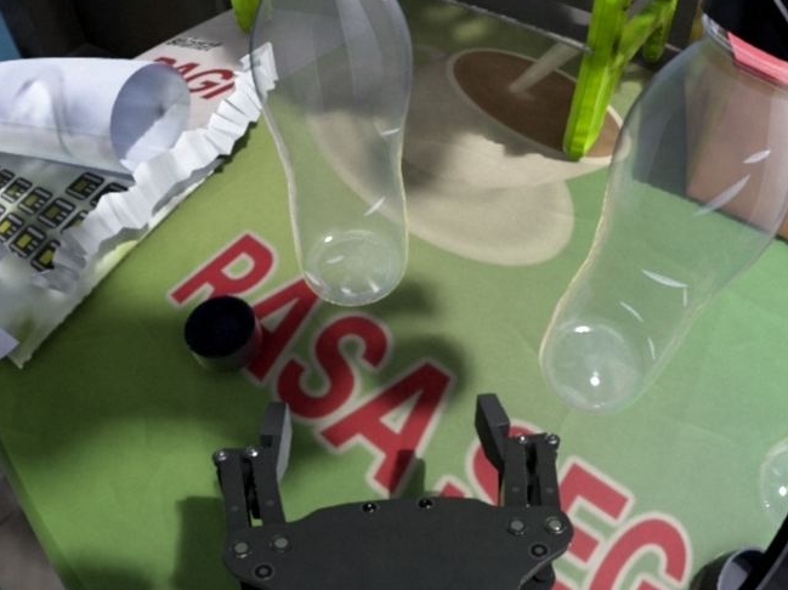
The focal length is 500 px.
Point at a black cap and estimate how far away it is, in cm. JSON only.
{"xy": [207, 333], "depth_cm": 27.4}
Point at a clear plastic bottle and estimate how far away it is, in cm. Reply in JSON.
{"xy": [334, 13], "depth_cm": 15.3}
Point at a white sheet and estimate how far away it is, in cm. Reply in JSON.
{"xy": [60, 221], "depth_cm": 34.6}
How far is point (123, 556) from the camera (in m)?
0.20
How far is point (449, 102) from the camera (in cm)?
40.5
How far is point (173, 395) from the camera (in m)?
0.25
